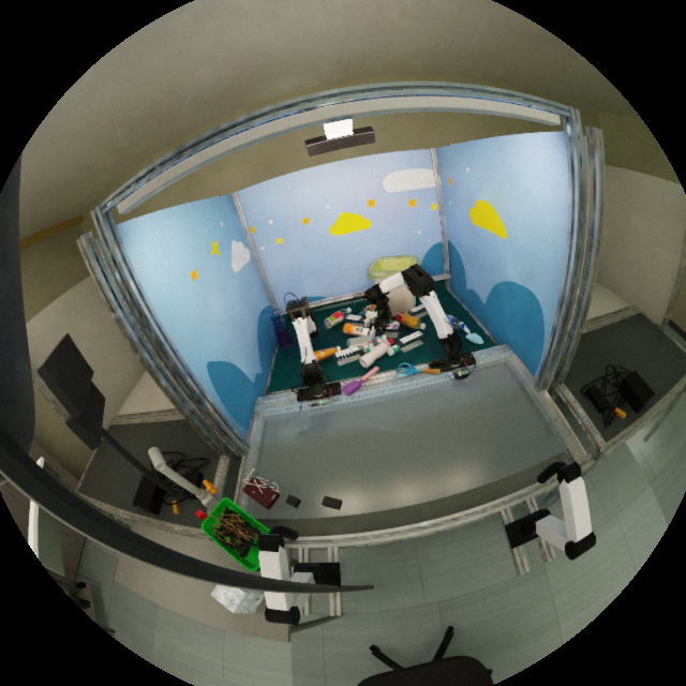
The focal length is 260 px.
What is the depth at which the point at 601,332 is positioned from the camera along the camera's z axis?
0.913m

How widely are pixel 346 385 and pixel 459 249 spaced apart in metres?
1.042

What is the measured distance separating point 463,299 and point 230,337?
4.469ft

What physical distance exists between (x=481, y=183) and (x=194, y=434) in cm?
179.2

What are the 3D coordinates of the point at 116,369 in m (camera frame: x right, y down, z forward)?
(-1.754, 0.203, 1.442)

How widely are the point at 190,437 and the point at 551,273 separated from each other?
65.43 inches

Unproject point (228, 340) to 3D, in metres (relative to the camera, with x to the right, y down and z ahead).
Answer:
(-0.496, -0.012, 1.045)

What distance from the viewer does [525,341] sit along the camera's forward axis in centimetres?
91.0

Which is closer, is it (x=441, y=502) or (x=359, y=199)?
(x=441, y=502)

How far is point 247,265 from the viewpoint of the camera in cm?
138.6

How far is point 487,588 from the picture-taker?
719 millimetres

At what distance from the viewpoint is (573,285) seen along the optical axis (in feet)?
1.804

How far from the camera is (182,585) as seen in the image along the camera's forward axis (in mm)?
464

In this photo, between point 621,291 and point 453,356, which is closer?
point 453,356

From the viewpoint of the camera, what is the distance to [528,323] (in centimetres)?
86.3

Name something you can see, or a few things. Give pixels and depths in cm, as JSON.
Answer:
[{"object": "blue purple glass vase", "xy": [283, 341], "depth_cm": 141.9}]

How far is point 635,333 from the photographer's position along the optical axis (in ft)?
2.626

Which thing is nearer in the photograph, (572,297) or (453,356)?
(572,297)
